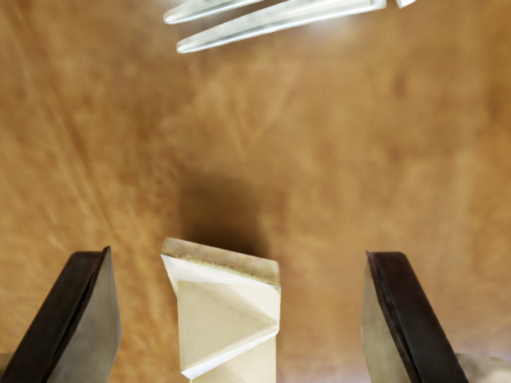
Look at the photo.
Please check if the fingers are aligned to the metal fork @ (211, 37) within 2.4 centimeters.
No.
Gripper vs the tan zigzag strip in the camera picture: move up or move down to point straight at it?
down
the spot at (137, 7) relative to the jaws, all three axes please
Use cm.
left: 1.8, up: 5.1, forward: 1.3
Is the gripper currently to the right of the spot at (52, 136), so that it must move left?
Yes.
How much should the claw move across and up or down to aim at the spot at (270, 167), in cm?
right: 0.7, up: 1.6
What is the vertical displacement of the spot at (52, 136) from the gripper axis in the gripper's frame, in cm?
up: 2.4
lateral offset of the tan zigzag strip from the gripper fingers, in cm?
left: 0.4
